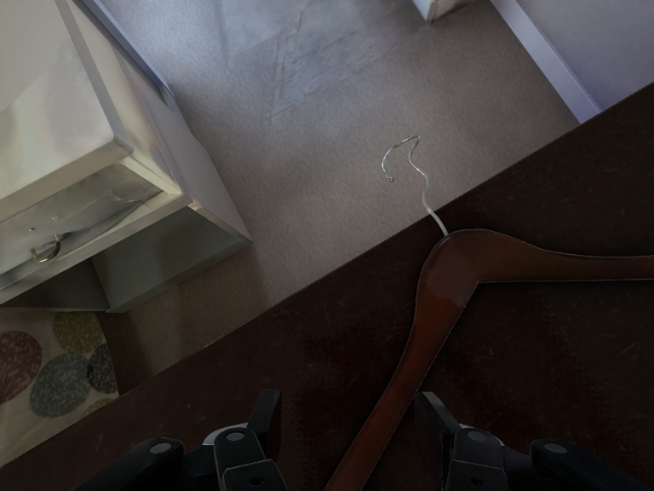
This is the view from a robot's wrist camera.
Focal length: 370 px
Give the depth of the wooden coat hanger at (453, 280) relative to the camera. Report lengths in cm. Number only. 28.1
Give the depth of the point at (151, 251) relative to the camera. Report lengths in cm. Number only. 105.1
Give the depth of the point at (429, 106) relative to the camera. Report lengths in cm. Number only. 116.2
